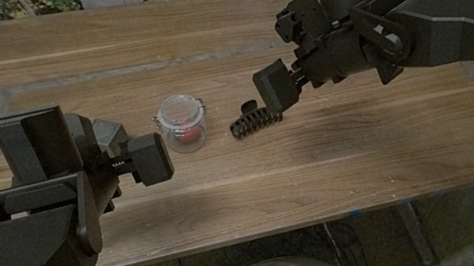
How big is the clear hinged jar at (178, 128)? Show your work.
Real size ≈ 10.9 cm
Edges: (178, 152), (180, 94)
Size in the image = √((180 − 178)² + (152 − 94)²) = 58 px
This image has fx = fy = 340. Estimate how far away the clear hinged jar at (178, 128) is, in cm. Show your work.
Depth = focal length × real size / size in the image = 340 × 10.9 / 58 = 63.9 cm
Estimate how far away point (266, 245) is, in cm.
147.2
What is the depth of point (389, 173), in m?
0.652
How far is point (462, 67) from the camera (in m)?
0.811
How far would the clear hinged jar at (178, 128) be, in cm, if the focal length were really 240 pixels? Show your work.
Depth = focal length × real size / size in the image = 240 × 10.9 / 58 = 45.1 cm
